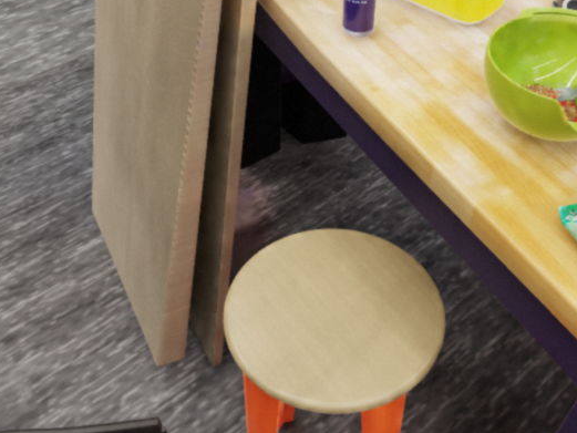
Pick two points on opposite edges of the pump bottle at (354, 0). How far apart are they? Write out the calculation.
Real size ≈ 4.6 cm
Opposite edges: (343, 0), (376, 2)
Size in the image = √((376 − 343)² + (2 − 0)²) = 33 px
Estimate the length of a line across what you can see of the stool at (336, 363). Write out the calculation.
Real size ≈ 28.2 cm
Opposite edges: (236, 363), (433, 363)
Size in the image = 433 − 236 = 197 px
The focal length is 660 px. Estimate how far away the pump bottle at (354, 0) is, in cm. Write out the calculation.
Distance = focal length × real size / size in the image = 660 × 4.6 / 33 = 92.0 cm
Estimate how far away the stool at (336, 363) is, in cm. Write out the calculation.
Distance = focal length × real size / size in the image = 660 × 28.2 / 197 = 94.5 cm
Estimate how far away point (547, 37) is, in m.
0.841
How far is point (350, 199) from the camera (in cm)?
212.1
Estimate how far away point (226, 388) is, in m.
1.655
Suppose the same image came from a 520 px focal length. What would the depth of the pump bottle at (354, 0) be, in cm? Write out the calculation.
Distance = focal length × real size / size in the image = 520 × 4.6 / 33 = 72.5 cm
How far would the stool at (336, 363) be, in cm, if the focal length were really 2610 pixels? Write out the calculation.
Distance = focal length × real size / size in the image = 2610 × 28.2 / 197 = 373.6 cm
